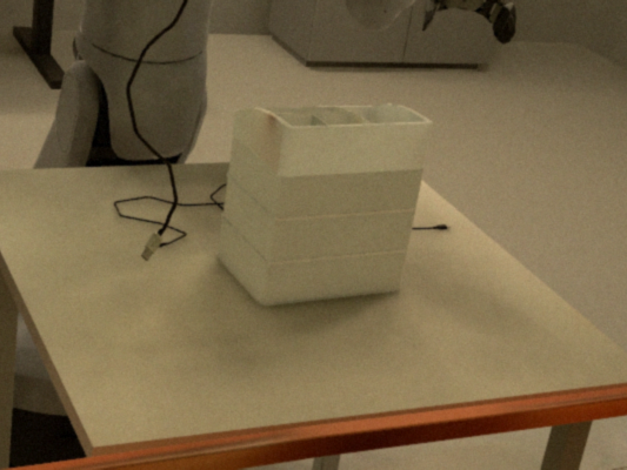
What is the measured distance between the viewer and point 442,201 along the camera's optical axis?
7.306ft

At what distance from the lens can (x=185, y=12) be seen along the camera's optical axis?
7.044 feet

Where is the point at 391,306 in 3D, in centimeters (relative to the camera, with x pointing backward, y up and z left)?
(-183.2, -10.2, -11.2)

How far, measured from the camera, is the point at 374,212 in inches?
70.56

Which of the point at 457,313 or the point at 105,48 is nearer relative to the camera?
the point at 457,313

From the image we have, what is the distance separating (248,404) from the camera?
1539 millimetres

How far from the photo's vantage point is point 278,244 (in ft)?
5.708

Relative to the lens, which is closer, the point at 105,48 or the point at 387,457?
the point at 105,48

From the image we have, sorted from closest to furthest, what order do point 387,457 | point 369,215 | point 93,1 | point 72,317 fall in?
point 72,317 < point 369,215 < point 93,1 < point 387,457

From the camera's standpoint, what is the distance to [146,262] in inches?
72.49

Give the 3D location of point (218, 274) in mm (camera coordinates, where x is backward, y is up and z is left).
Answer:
(-1842, -57, 137)

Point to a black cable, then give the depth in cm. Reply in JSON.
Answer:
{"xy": [155, 241], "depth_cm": 164.9}

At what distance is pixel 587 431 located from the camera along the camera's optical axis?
71.64 inches

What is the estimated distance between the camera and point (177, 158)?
241.5 cm

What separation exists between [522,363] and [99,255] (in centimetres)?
62.0

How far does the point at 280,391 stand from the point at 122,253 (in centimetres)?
40.4

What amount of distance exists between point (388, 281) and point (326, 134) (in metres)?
0.279

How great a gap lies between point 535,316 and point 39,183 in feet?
2.646
